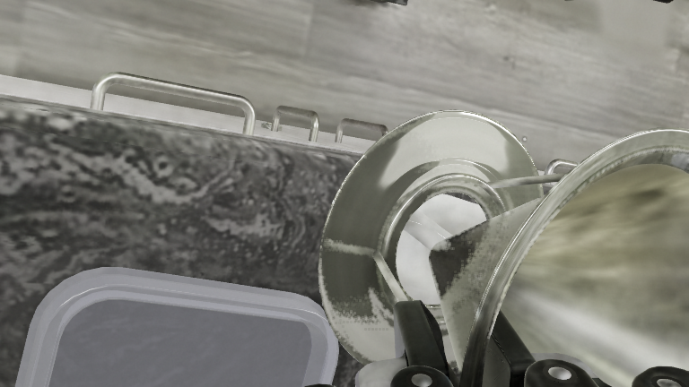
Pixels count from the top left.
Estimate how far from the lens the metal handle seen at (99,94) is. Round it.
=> 15 inches
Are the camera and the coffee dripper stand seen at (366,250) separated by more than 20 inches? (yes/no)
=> no
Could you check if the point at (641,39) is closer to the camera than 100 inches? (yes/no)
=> yes
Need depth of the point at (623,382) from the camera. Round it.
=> 8 inches
